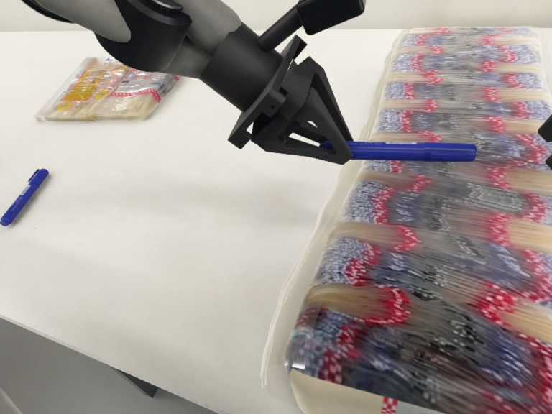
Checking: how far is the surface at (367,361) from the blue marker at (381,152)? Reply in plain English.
A straight line from the surface at (367,361) to the blue marker at (381,152) would be 0.17 metres long.
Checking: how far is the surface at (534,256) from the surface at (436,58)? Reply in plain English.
A straight line from the surface at (534,256) to the surface at (436,58) would be 0.37 metres long.
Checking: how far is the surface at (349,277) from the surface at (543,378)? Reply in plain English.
A straight line from the surface at (349,277) to the surface at (543,378) would be 0.14 metres long.
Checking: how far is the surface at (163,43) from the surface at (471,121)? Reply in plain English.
A straight line from the surface at (163,43) to the surface at (471,121) would be 0.36 metres long.
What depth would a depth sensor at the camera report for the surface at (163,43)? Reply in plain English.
The surface at (163,43) appears at a camera distance of 0.25 metres.
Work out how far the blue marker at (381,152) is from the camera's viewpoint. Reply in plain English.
Looking through the camera, the blue marker at (381,152) is about 0.32 metres away.
